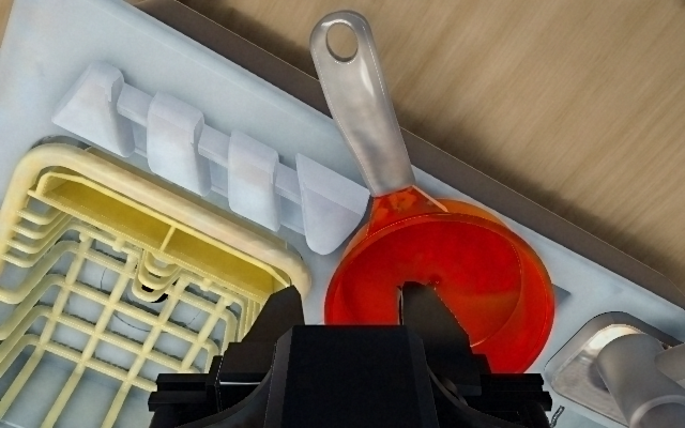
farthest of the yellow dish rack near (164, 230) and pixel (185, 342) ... Pixel (185, 342)
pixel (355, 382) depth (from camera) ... 10.4 cm
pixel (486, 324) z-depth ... 27.0 cm
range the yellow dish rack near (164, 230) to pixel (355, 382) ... 18.9 cm
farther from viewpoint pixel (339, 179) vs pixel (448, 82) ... Pixel (448, 82)
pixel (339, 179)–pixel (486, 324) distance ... 9.7 cm
